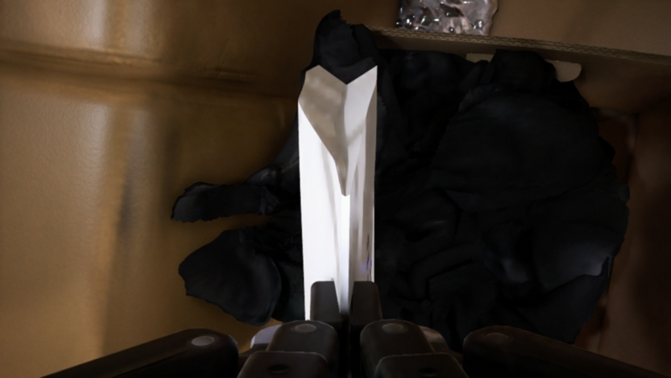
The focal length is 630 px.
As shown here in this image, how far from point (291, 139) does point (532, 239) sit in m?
0.220

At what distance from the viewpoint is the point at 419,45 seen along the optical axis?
59.9cm

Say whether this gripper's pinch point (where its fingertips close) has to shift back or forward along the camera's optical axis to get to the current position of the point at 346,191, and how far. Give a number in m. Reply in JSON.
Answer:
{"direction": "back", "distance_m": 0.035}

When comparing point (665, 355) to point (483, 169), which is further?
point (665, 355)

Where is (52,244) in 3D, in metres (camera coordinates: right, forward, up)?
(-0.200, 0.445, -0.039)

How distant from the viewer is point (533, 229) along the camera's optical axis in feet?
1.697

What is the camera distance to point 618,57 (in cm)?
53.3

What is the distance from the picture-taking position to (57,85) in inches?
17.10

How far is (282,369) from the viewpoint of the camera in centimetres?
8.8

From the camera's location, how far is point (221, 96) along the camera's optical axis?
50.0cm

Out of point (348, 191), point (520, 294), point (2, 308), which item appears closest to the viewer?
point (348, 191)

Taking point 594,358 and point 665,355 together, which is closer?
point 594,358

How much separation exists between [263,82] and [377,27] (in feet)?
0.393

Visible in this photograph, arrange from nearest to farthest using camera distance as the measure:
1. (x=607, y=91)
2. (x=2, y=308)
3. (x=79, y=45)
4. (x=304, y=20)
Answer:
(x=79, y=45) → (x=2, y=308) → (x=304, y=20) → (x=607, y=91)

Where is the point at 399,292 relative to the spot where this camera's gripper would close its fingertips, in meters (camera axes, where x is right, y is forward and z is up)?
(0.053, 0.383, -0.056)

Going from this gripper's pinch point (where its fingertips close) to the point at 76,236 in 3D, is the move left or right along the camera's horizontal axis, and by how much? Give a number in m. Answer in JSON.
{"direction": "left", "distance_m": 0.184}

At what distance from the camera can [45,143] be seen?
0.437m

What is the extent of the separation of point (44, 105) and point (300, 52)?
231mm

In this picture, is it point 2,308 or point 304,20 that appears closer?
point 2,308

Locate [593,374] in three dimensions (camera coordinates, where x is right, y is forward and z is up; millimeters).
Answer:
(40, 97, -28)

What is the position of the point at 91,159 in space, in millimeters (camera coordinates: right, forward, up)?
(-168, 435, 21)

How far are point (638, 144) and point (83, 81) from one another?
2.037 feet

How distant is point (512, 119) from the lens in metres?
0.502

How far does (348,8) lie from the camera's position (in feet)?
2.078

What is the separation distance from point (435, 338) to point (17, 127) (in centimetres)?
40.0

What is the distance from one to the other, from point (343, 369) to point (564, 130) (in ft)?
1.357

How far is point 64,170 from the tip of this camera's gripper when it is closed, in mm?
336
